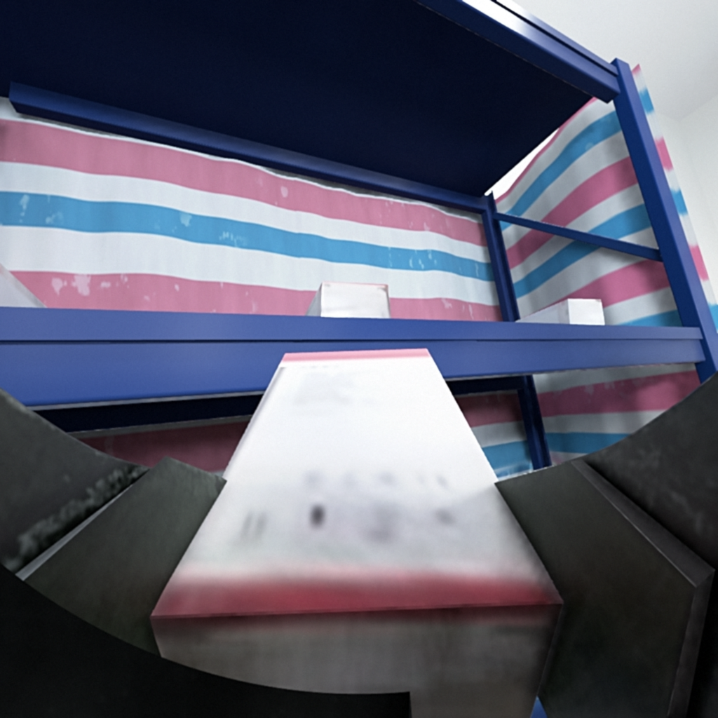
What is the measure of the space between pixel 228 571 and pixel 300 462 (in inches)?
1.20

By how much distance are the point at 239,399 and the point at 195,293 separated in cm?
22.4

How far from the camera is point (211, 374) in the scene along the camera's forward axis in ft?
0.742

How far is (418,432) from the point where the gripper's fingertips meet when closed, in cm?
2.7

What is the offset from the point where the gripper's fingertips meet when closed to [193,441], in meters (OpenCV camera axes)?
(-0.290, 0.103, 0.460)

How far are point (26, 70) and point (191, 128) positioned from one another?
24.2 centimetres

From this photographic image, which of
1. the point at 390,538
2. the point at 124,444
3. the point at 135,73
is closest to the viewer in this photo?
the point at 390,538

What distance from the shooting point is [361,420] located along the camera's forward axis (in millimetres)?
104

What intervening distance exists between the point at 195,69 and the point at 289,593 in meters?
0.790

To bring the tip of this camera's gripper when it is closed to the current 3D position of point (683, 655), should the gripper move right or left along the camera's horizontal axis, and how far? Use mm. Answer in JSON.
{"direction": "right", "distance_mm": 35}

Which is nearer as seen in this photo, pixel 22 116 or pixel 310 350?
pixel 310 350

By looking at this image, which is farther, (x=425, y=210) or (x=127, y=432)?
(x=425, y=210)

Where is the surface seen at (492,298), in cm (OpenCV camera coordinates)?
(42.2, -19.2, 100.9)

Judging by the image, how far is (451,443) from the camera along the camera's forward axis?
0.092 meters

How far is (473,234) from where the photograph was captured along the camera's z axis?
1.026m

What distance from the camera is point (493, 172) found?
891 millimetres

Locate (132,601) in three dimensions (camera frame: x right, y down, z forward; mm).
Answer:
(-34, 37, 48)

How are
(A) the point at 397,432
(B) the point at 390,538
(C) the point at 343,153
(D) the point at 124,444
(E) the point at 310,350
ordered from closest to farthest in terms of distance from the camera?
(B) the point at 390,538
(A) the point at 397,432
(E) the point at 310,350
(D) the point at 124,444
(C) the point at 343,153

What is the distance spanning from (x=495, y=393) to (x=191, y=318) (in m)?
0.867

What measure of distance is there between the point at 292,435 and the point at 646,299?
835 mm

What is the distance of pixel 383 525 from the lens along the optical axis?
67 mm

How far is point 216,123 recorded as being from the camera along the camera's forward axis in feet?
2.159

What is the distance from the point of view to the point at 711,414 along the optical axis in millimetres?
32

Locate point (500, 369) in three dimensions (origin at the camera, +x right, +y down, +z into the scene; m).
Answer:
(0.153, 0.011, 0.345)

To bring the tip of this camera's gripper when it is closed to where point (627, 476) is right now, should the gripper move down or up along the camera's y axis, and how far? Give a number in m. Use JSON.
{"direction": "up", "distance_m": 0.026}

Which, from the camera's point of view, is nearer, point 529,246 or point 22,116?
point 22,116

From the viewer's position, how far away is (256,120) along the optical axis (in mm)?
662
